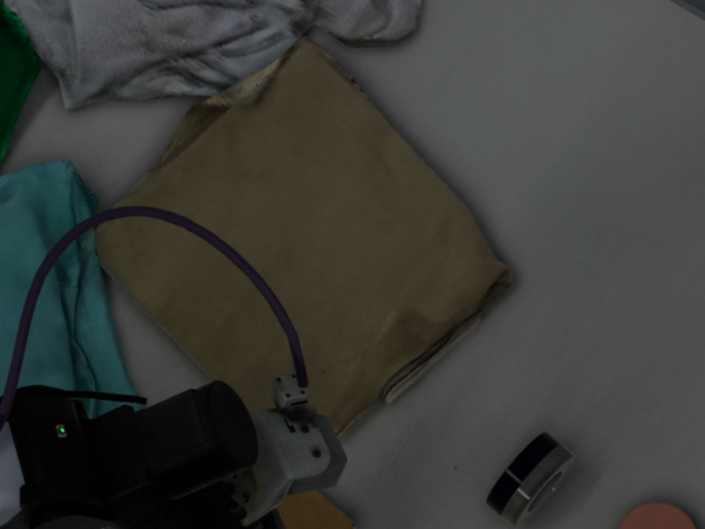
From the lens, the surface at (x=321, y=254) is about 2.28 m away.
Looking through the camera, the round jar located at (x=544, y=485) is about 2.20 m away.
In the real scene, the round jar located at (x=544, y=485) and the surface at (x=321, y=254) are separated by 0.23 m, point to point.
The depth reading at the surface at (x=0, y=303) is 2.27 m.
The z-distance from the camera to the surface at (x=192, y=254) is 2.28 m.
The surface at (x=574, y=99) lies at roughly 2.34 m from the camera.
